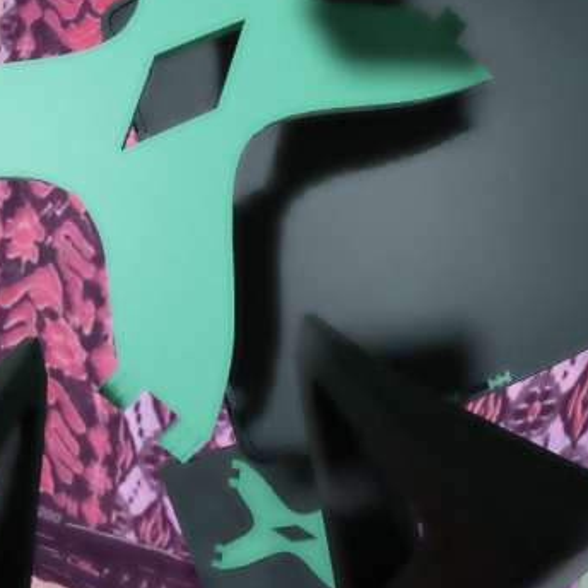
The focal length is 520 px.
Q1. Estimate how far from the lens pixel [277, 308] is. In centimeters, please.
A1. Its depth is about 19.3 cm.

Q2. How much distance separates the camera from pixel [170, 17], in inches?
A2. It's 4.6 in away.

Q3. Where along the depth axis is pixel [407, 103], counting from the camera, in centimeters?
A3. Roughly 13.7 cm from the viewpoint.

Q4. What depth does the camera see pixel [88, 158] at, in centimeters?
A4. 11.4 cm from the camera.

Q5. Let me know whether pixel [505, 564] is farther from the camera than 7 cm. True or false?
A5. false

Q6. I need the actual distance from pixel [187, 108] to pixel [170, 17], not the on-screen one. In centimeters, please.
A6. 7.8 cm

